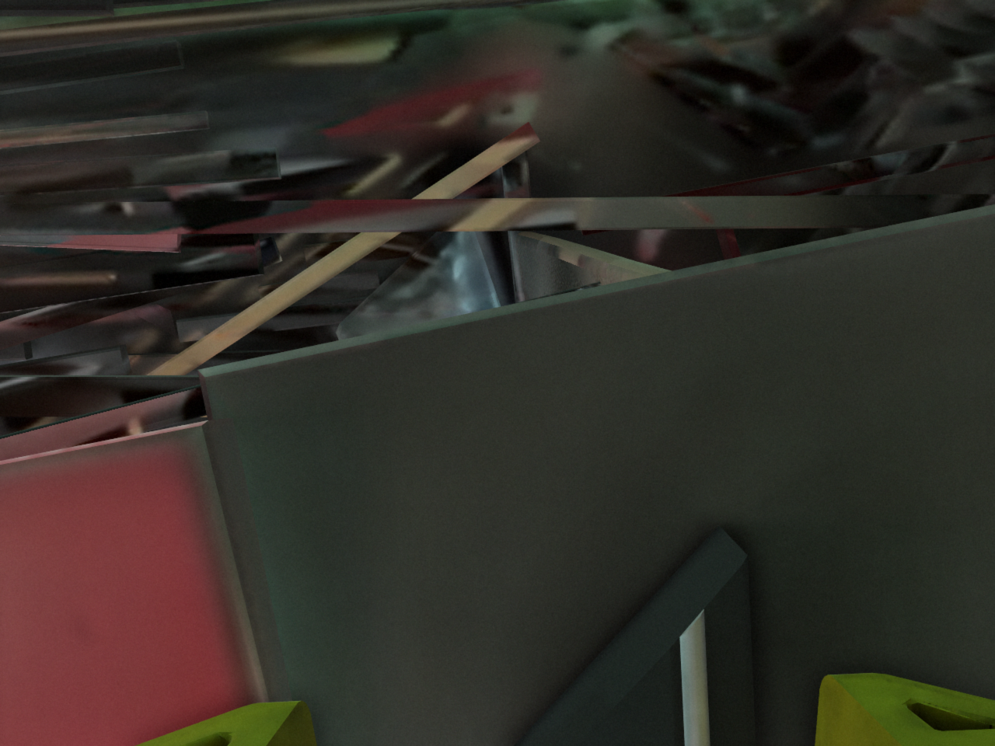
What's the planar correction from the current tool axis to pixel <632, 627>? Answer: right: 0.008 m and up: 0.000 m
The gripper should point straight at pixel <646, 618>. How far must it move in each in-plane direction? Answer: right: 0.010 m and up: 0.002 m
whats the distance gripper tips -> pixel <539, 726> Answer: 0.016 m
